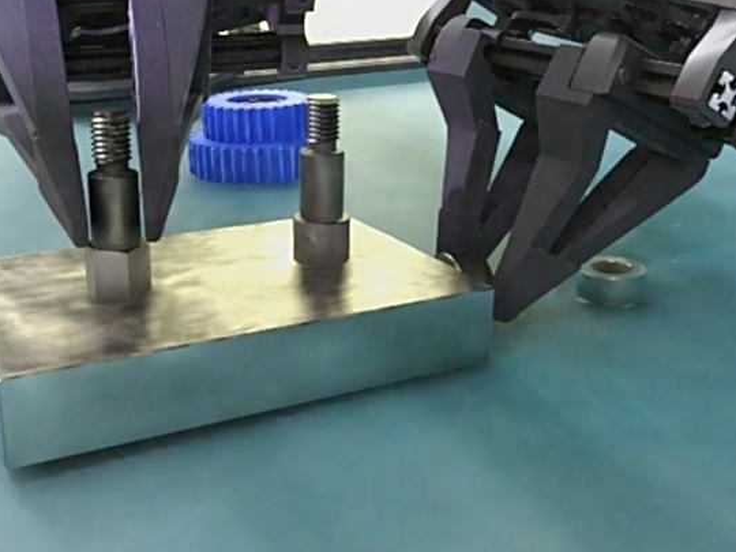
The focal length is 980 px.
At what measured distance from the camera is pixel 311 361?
0.281 metres

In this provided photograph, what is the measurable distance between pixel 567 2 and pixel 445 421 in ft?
0.506

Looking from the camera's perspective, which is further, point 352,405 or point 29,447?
point 352,405

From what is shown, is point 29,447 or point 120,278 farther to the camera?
point 120,278

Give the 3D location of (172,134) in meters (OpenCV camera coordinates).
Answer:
(-0.058, -0.042, 0.287)

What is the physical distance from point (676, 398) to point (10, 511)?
0.612ft

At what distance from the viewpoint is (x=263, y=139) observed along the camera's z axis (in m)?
0.535

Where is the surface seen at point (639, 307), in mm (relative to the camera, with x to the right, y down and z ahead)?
(98, 11, 359)

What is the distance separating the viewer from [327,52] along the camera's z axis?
1.013 m

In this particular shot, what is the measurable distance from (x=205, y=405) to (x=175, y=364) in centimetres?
1.6

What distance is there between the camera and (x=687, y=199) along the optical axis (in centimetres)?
49.2

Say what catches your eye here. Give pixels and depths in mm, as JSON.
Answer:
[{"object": "spacer collar", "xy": [612, 289], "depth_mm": 357}, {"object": "large blue gear", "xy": [233, 166], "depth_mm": 528}, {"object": "metal base plate", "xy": [273, 323], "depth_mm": 275}]

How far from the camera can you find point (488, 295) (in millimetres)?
308

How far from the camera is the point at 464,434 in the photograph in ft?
0.897

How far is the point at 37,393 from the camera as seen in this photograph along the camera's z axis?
0.796ft

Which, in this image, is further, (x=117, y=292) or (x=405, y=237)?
(x=405, y=237)

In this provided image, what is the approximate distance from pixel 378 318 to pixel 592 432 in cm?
6.8

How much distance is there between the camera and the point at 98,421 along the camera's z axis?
0.831ft
